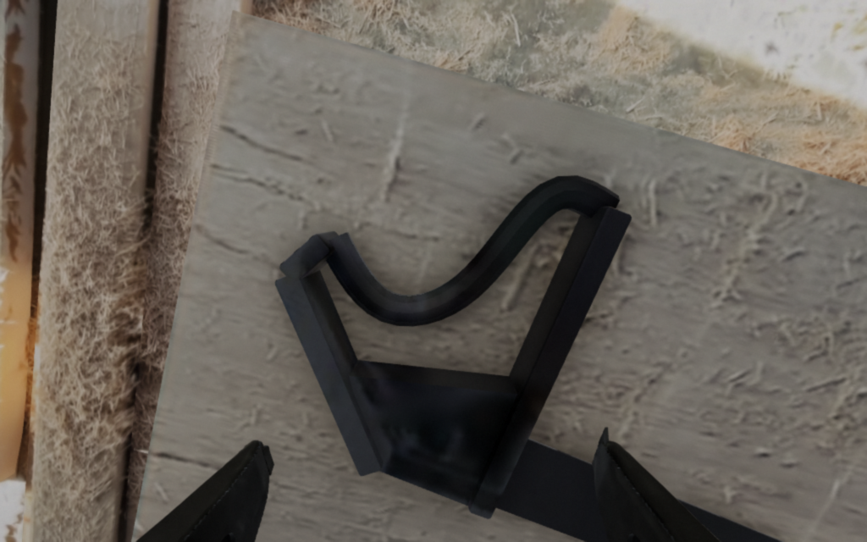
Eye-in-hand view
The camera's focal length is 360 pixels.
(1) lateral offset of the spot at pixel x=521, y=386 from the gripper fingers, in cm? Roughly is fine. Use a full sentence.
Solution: Seen from the wrist camera, the spot at pixel x=521, y=386 is offset from the fingertips by 3 centimetres right.
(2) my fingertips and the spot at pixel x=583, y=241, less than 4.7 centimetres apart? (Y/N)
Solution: N
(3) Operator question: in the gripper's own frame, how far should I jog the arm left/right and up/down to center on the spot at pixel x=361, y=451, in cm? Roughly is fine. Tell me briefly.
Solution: Shift 2 centimetres left and 1 centimetre down.
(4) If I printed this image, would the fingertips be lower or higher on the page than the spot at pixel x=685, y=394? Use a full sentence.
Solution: In the image, the fingertips appear lower than the spot at pixel x=685, y=394.
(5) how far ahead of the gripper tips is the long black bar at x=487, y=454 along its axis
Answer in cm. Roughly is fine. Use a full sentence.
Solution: For the fingertips to be even with the long black bar at x=487, y=454, the arm must advance 1 centimetre.
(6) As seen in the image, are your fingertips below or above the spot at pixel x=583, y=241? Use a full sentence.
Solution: The fingertips appear below the spot at pixel x=583, y=241 in the image.
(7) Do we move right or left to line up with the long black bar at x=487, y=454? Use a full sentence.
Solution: The side of the gripper that the long black bar at x=487, y=454 is on is the right.
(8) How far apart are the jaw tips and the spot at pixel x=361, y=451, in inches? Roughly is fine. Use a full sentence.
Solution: From the fingertips, the distance to the spot at pixel x=361, y=451 comes to 1 inch.
